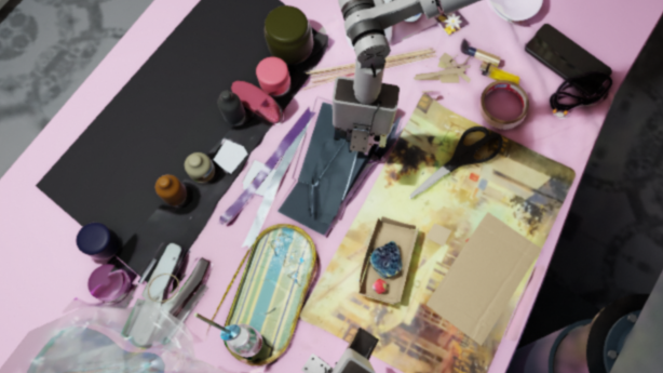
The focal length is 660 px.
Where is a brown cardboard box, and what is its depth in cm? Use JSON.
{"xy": [386, 234], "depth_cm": 117.3}
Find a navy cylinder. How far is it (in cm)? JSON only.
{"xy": [97, 238], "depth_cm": 109.7}
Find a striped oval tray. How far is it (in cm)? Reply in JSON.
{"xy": [272, 316], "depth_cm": 111.9}
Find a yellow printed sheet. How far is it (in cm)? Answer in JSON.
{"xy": [430, 346], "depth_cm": 112.0}
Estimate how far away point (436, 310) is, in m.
1.139
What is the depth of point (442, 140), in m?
1.245
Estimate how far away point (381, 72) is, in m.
0.898
